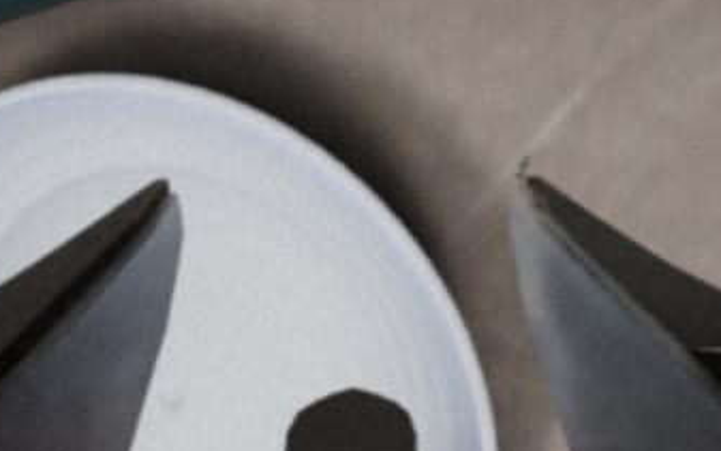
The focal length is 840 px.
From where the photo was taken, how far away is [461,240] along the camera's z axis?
0.220 metres

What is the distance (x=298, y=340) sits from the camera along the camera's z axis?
23.6 cm

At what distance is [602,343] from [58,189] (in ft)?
0.615

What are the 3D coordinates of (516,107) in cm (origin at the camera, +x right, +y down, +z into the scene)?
(3.9, -2.9, 20.8)

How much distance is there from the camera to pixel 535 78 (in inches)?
8.05

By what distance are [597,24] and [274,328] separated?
0.118m

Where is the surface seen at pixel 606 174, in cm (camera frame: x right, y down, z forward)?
(6.0, -1.3, 20.6)

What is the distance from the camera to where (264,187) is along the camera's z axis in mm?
226

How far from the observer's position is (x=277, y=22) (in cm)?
21.7

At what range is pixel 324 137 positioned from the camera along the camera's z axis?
22.2 cm

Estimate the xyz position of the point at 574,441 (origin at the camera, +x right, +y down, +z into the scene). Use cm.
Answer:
(2.8, 2.8, 11.2)

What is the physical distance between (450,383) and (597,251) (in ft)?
0.386

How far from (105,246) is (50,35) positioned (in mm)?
149

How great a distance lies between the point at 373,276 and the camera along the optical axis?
0.732 feet

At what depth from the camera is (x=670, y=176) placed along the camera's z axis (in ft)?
0.665

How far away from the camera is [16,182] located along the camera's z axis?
24.4 centimetres
